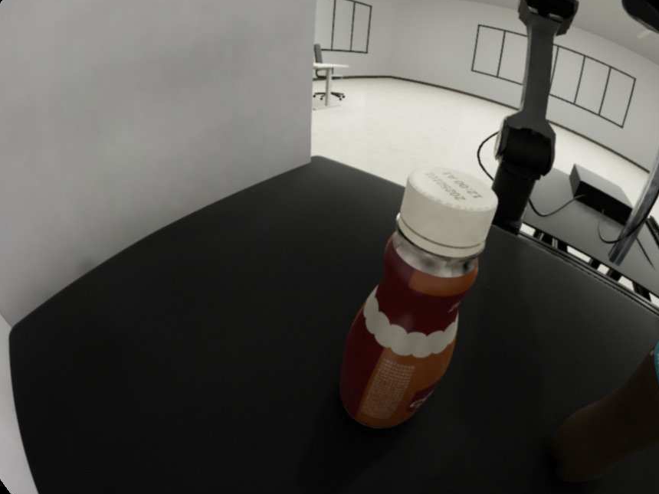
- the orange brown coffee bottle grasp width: 38 mm.
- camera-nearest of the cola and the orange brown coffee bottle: The orange brown coffee bottle.
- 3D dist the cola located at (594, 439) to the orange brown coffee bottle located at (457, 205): 186 mm.
